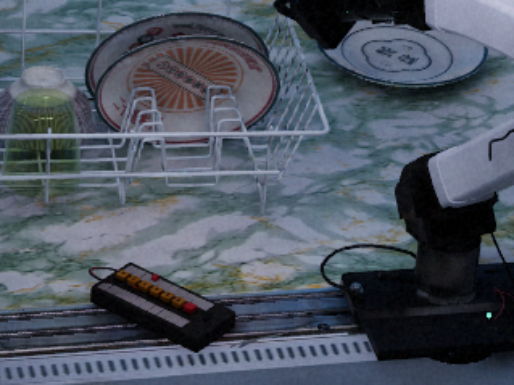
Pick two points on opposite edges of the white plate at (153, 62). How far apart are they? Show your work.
Actual size ≈ 19.4 cm
Edges: (97, 83), (280, 83)
Apparent size = 280 - 97 = 183 px
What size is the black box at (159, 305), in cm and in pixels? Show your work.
Actual size ≈ 15.1 cm
Edges: (88, 272), (222, 335)
Apparent size = √((222 - 88)² + (335 - 272)²) = 148 px
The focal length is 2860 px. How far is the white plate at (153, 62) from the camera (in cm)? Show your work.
Distance = focal length · actual size / apparent size = 2860 · 19.4 / 183 = 303.2 cm
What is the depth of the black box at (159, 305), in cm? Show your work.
Distance = focal length · actual size / apparent size = 2860 · 15.1 / 148 = 291.8 cm
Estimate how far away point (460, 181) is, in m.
2.742
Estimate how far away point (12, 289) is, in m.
2.823
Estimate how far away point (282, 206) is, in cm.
300.2
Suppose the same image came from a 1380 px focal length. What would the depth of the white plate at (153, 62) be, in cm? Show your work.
Distance = focal length · actual size / apparent size = 1380 · 19.4 / 183 = 146.3 cm
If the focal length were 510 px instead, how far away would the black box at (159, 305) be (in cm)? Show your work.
Distance = focal length · actual size / apparent size = 510 · 15.1 / 148 = 52.0 cm
